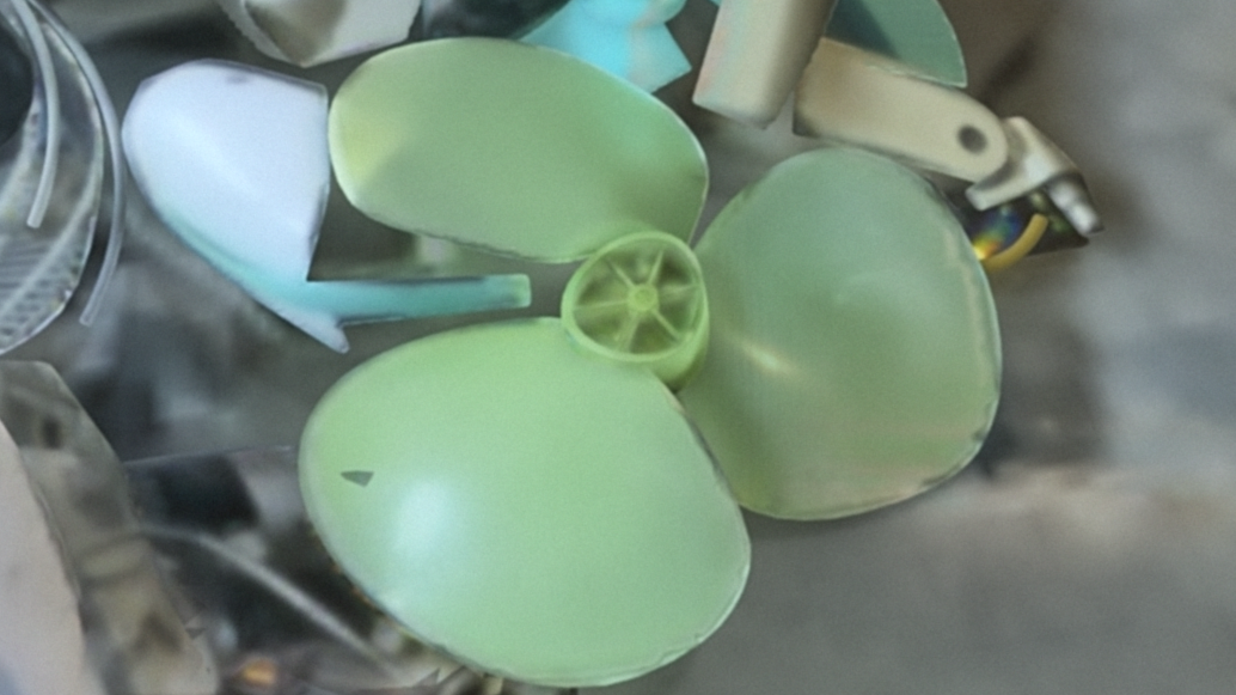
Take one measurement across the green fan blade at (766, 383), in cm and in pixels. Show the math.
Real size ≈ 30.5 cm
Endpoints: (389, 349), (996, 404)
Size in pixels = √((996 - 389)² + (404 - 349)²) = 609 px
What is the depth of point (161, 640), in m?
0.62
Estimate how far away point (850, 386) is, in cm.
70.3
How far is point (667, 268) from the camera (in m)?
0.68
